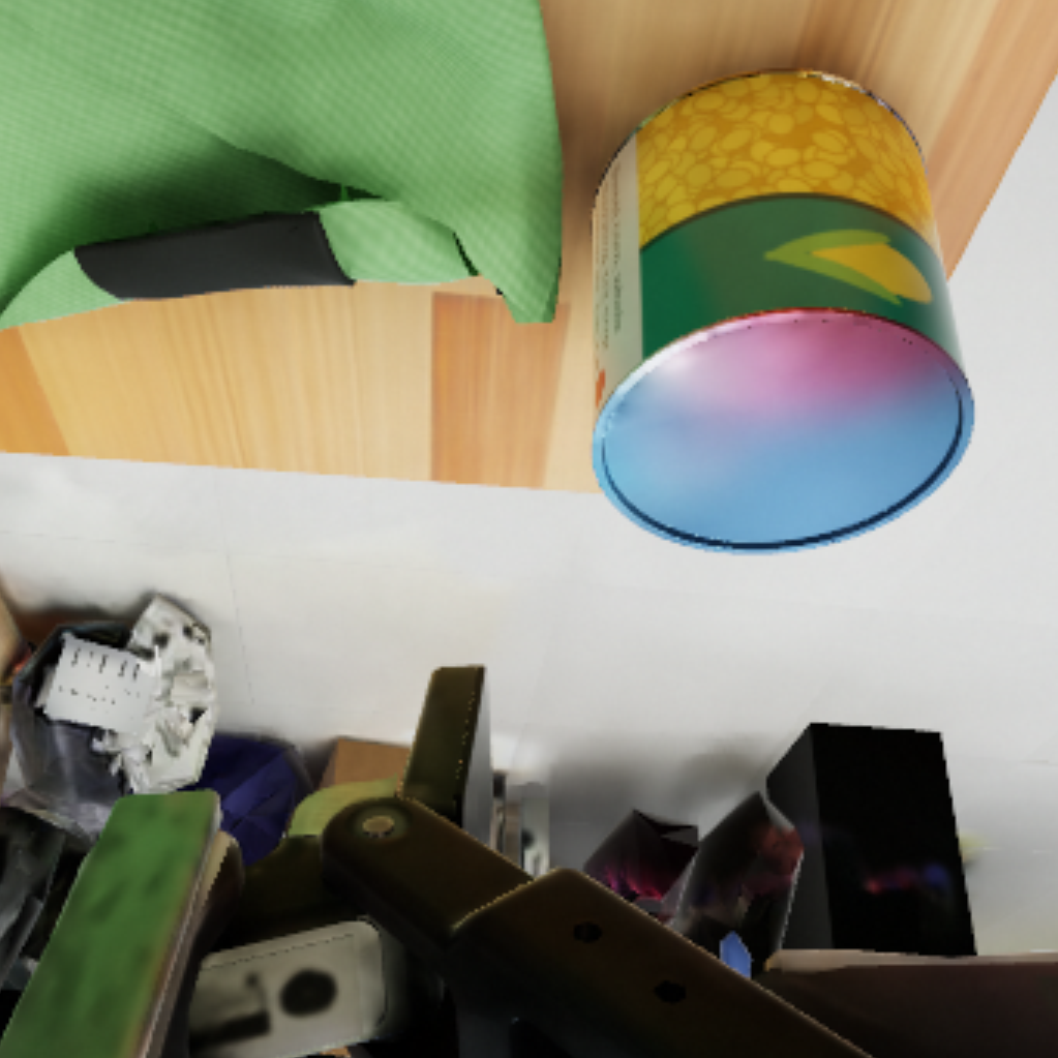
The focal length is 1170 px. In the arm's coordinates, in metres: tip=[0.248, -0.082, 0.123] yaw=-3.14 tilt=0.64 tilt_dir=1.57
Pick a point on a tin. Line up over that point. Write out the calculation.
Tin: pixel (746, 268)
Where the gripper would land: (770, 410)
Error right in the picture ≈ -0.006 m
Error up in the picture ≈ 0.022 m
Picture right, in the arm's axes = (cos(yaw), sin(yaw)) = (cos(-3.14), sin(-3.14)) = (-1.000, -0.002)
Picture up, in the arm's axes = (-sin(yaw), cos(yaw)) = (0.002, -1.000)
Move = error right * picture right + error up * picture up = -0.006 * (-1.000, -0.002) + 0.022 * (0.002, -1.000) = (0.006, -0.022) m
New position = tip + move = (0.248, -0.082) + (0.006, -0.022) = (0.254, -0.104) m
Distance to move = sqrt(0.006^2 + (-0.022)^2) = 0.023 m
Lined up before the move (within 0.02 m)? 0.023 >= 0.02, so no
